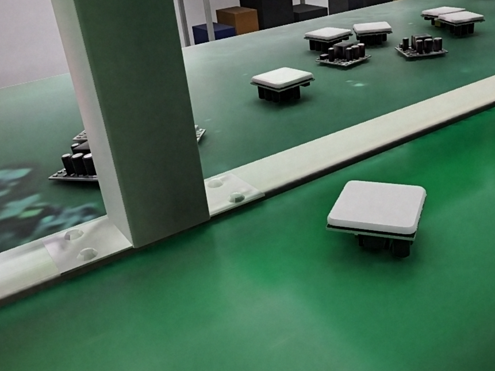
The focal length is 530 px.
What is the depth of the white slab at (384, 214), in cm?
23.1
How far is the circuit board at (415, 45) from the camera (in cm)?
53.0
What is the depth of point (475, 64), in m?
0.47
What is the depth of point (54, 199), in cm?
30.2
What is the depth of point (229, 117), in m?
0.40
